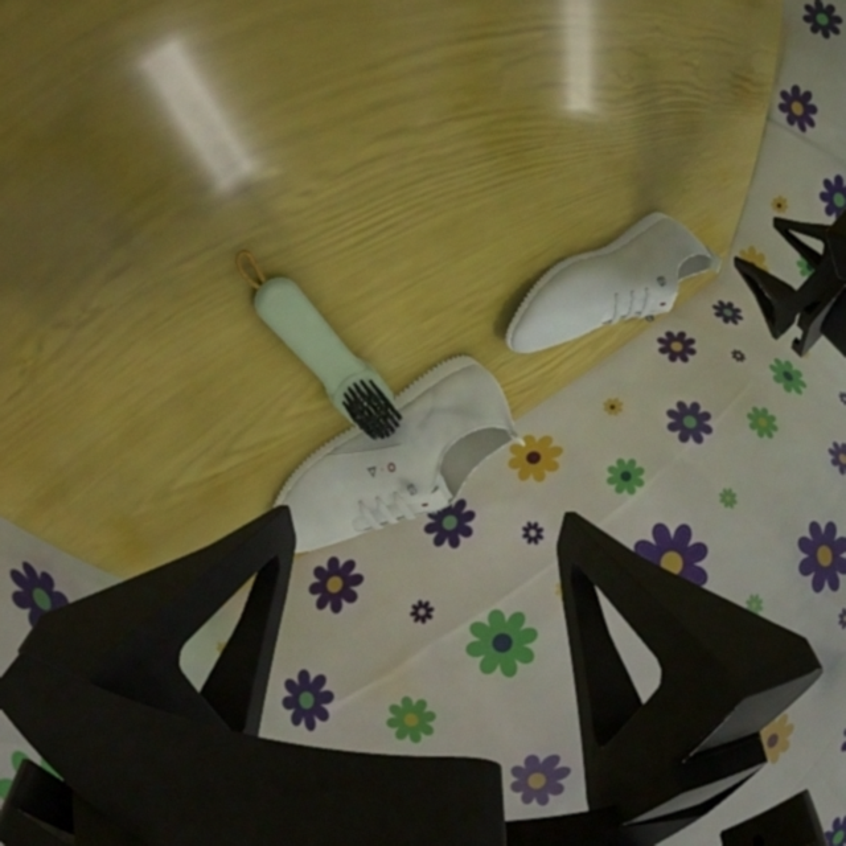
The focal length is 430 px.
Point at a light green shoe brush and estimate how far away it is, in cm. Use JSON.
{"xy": [354, 393], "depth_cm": 30.6}
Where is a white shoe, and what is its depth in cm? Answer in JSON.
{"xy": [616, 278], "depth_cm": 34.7}
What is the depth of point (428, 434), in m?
0.356
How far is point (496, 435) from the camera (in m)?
0.386
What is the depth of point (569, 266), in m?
0.357
